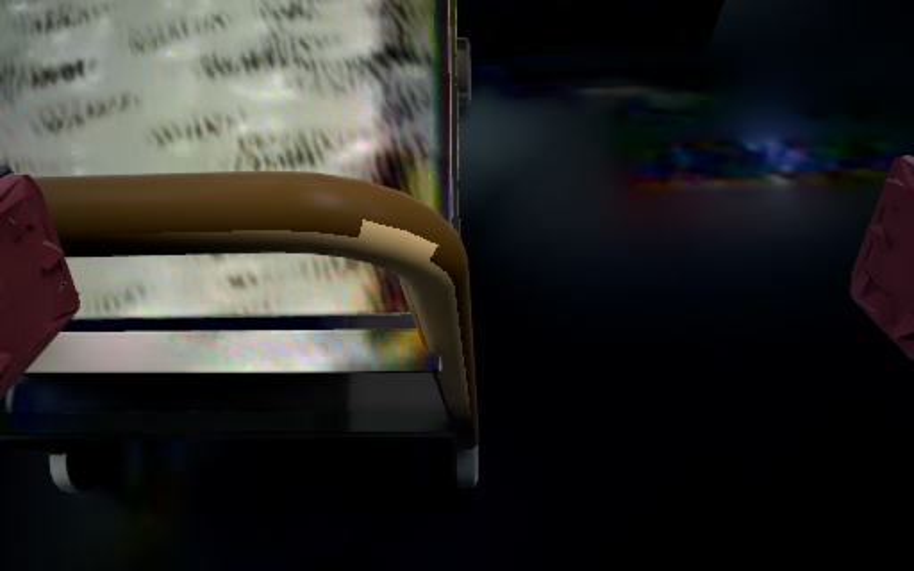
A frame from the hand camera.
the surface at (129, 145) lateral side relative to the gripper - left
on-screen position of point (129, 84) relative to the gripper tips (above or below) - above
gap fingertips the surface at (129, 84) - 0.331 metres
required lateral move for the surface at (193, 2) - left
